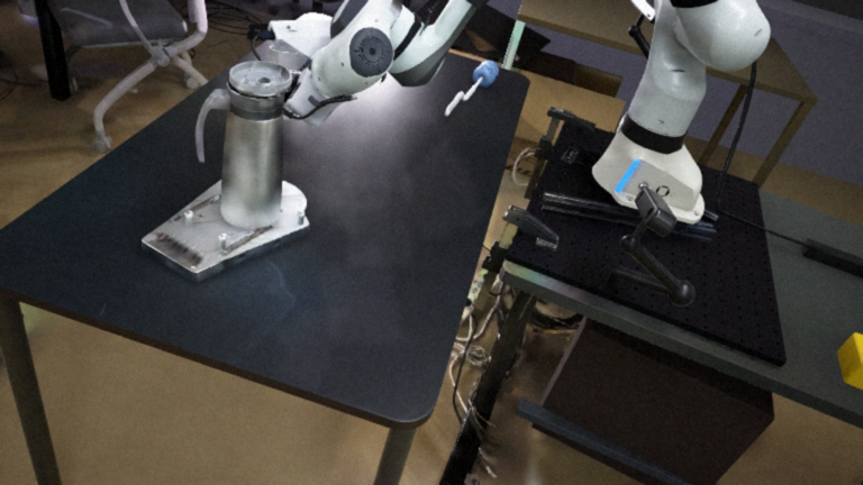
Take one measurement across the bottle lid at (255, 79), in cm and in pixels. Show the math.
True size ≈ 8.5 cm
Edges: (229, 79), (291, 79)
Apparent size = 291 - 229 = 62 px
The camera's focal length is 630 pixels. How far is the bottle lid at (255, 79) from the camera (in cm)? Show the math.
Distance = focal length * true size / apparent size = 630 * 8.5 / 62 = 86.4 cm
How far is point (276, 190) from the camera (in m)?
1.001
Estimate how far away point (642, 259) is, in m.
0.922
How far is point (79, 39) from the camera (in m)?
2.118
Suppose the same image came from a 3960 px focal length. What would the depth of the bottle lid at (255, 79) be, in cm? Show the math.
Distance = focal length * true size / apparent size = 3960 * 8.5 / 62 = 542.9 cm
